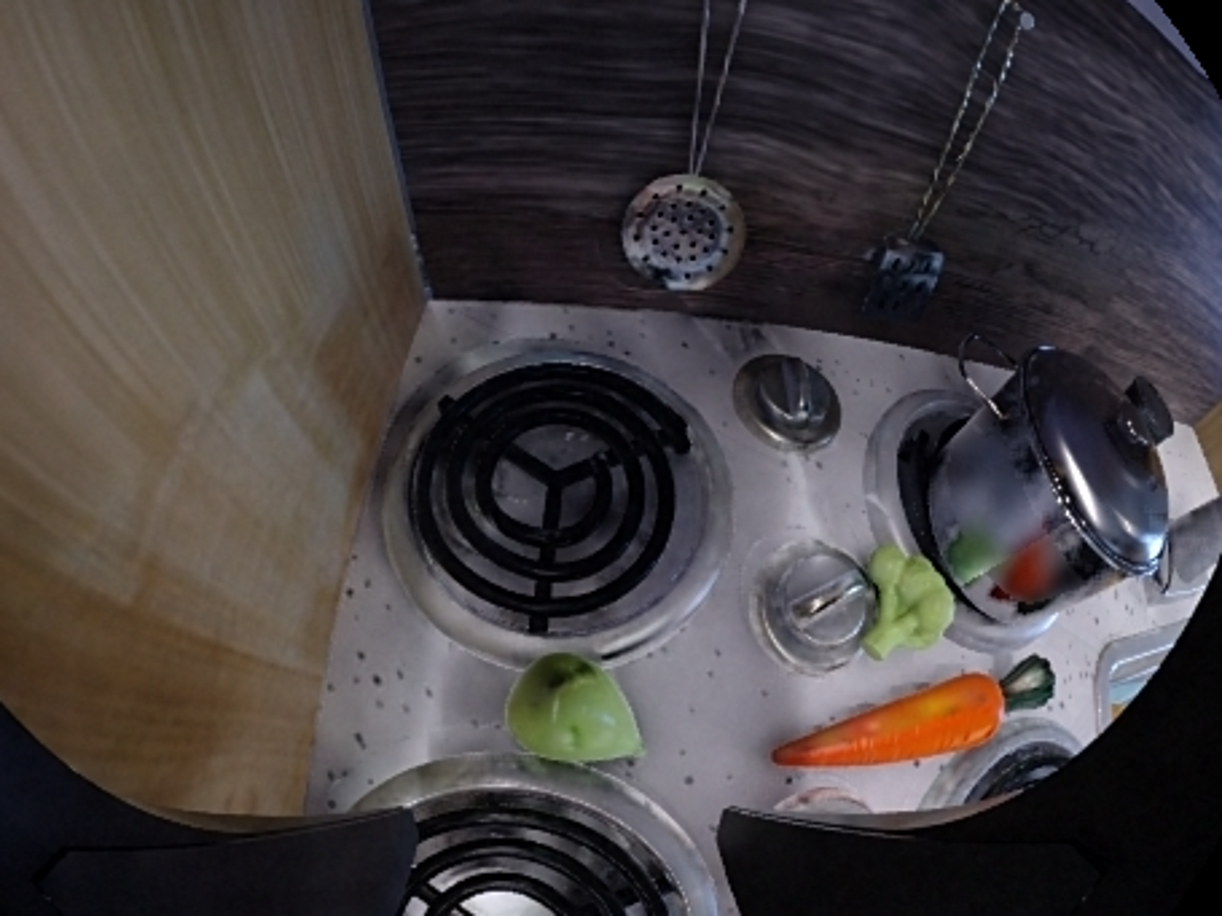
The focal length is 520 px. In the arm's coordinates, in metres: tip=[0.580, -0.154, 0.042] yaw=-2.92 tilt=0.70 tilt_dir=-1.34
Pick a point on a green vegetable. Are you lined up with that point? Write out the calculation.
Green vegetable: pixel (557, 699)
Going straight down, the gripper lands at: (567, 802)
Error right in the image ≈ -0.003 m
Error up in the image ≈ 0.032 m
Image right, in the arm's axes = (cos(yaw), sin(yaw)) = (cos(-2.92), sin(-2.92)) = (-0.976, -0.220)
Image up, in the arm's axes = (-sin(yaw), cos(yaw)) = (0.220, -0.976)
Move = error right * image right + error up * image up = -0.003 * (-0.976, -0.220) + 0.032 * (0.220, -0.976) = (0.010, -0.031) m
Goal = tip + move = (0.580, -0.154) + (0.010, -0.031) = (0.590, -0.185) m
Length of the move = sqrt(0.010^2 + (-0.031)^2) = 0.033 m
Lined up (within 0.02 m)? 0.033 >= 0.02, so no
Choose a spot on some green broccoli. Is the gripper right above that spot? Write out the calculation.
Green broccoli: pixel (901, 621)
Going straight down, the gripper lands at: (567, 802)
Error right in the image ≈ 0.118 m
Error up in the image ≈ 0.049 m
Image right, in the arm's axes = (cos(yaw), sin(yaw)) = (cos(-2.92), sin(-2.92)) = (-0.976, -0.220)
Image up, in the arm's axes = (-sin(yaw), cos(yaw)) = (0.220, -0.976)
Move = error right * image right + error up * image up = 0.118 * (-0.976, -0.220) + 0.049 * (0.220, -0.976) = (-0.104, -0.074) m
Goal = tip + move = (0.580, -0.154) + (-0.104, -0.074) = (0.476, -0.228) m
Length of the move = sqrt((-0.104)^2 + (-0.074)^2) = 0.128 m
Lined up (within 0.02 m)? 0.128 >= 0.02, so no
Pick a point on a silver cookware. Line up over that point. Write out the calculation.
Silver cookware: pixel (1086, 439)
Going straight down, the gripper lands at: (567, 802)
Error right in the image ≈ 0.159 m
Error up in the image ≈ 0.080 m
Image right, in the arm's axes = (cos(yaw), sin(yaw)) = (cos(-2.92), sin(-2.92)) = (-0.976, -0.220)
Image up, in the arm's axes = (-sin(yaw), cos(yaw)) = (0.220, -0.976)
Move = error right * image right + error up * image up = 0.159 * (-0.976, -0.220) + 0.080 * (0.220, -0.976) = (-0.138, -0.113) m
Goal = tip + move = (0.580, -0.154) + (-0.138, -0.113) = (0.442, -0.267) m
Length of the move = sqrt((-0.138)^2 + (-0.113)^2) = 0.178 m
Lined up before moving (within 0.02 m)? 0.178 >= 0.02, so no
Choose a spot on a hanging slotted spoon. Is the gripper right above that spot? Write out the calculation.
Hanging slotted spoon: pixel (726, 216)
Going straight down, the gripper lands at: (567, 802)
Error right in the image ≈ 0.066 m
Error up in the image ≈ 0.208 m
Image right, in the arm's axes = (cos(yaw), sin(yaw)) = (cos(-2.92), sin(-2.92)) = (-0.976, -0.220)
Image up, in the arm's axes = (-sin(yaw), cos(yaw)) = (0.220, -0.976)
Move = error right * image right + error up * image up = 0.066 * (-0.976, -0.220) + 0.208 * (0.220, -0.976) = (-0.019, -0.218) m
Goal = tip + move = (0.580, -0.154) + (-0.019, -0.218) = (0.561, -0.372) m
Length of the move = sqrt((-0.019)^2 + (-0.218)^2) = 0.219 m
Lined up (within 0.02 m)? 0.219 >= 0.02, so no
